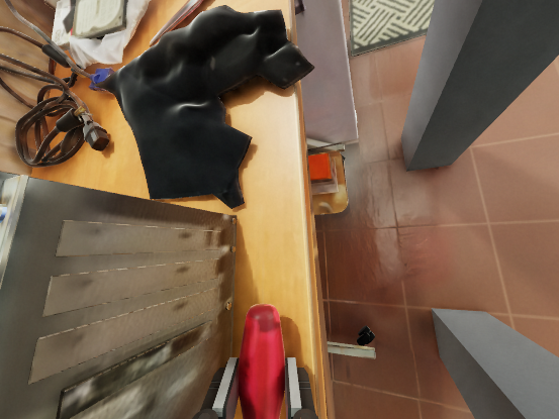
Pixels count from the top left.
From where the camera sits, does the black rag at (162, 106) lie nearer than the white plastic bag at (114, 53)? yes
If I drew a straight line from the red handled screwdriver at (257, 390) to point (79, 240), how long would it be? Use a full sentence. A straight line from the red handled screwdriver at (257, 390) to point (79, 240) would be 120mm long.
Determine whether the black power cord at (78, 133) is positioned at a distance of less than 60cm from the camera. yes
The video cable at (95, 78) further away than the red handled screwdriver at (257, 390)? yes
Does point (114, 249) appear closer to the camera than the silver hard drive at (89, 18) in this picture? yes
